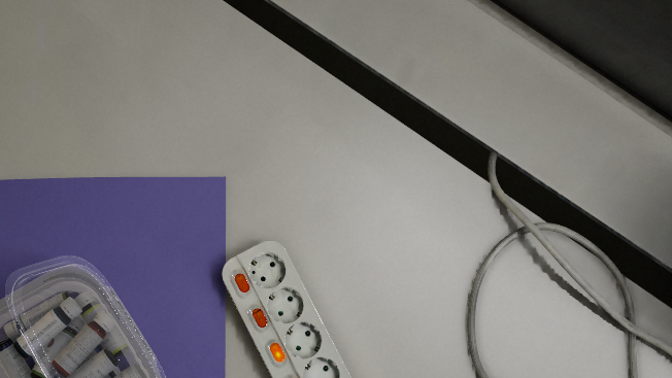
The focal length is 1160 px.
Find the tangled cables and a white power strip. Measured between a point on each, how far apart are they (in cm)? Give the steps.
Tangled cables: at (551, 249), depth: about 123.8 cm
White power strip: at (322, 371), depth: about 124.6 cm
Gap in the image plane: about 27.8 cm
Depth gap = 124.6 - 123.8 = 0.8 cm
Distance = sqrt(gap in the image plane^2 + depth gap^2) = sqrt(27.8^2 + 0.8^2) = 27.8 cm
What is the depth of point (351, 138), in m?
1.303
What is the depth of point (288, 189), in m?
1.295
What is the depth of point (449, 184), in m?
1.296
